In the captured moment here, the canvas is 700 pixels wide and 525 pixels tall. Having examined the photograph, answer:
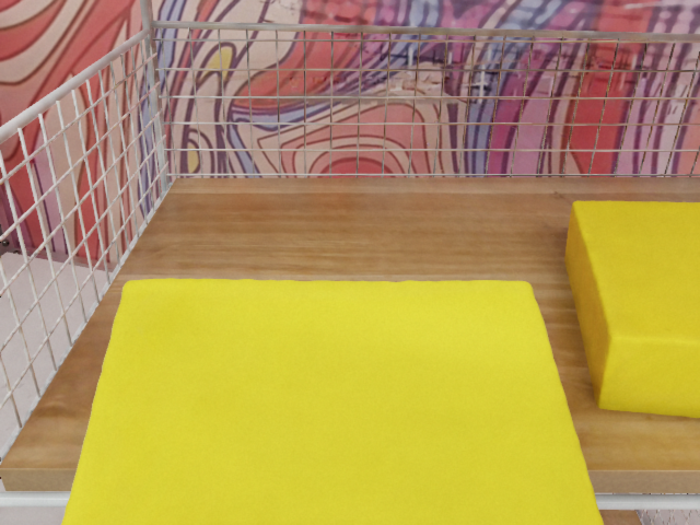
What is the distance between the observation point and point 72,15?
0.624 m

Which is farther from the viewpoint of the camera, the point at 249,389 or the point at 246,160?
the point at 246,160

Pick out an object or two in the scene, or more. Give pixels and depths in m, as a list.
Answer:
- white wire shelf [531,235]: 0.268 m

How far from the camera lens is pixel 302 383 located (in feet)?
0.307

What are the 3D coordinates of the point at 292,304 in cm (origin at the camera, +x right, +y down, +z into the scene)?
(-0.9, 0.7, 10.4)

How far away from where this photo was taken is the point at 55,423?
0.176 metres

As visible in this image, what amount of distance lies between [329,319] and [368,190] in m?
0.212

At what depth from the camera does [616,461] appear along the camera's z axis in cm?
16.4

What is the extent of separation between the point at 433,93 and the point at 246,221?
1.088 ft

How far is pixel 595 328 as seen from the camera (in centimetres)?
18.7

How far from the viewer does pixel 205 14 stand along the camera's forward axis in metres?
0.588

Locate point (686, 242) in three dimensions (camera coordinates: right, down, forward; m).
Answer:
(0.107, -0.006, 0.206)

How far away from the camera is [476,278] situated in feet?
0.786

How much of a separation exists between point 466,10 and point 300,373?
1.624 ft

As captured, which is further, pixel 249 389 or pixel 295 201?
pixel 295 201

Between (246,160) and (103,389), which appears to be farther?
(246,160)

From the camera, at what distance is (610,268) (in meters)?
0.195

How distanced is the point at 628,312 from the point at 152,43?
0.756ft
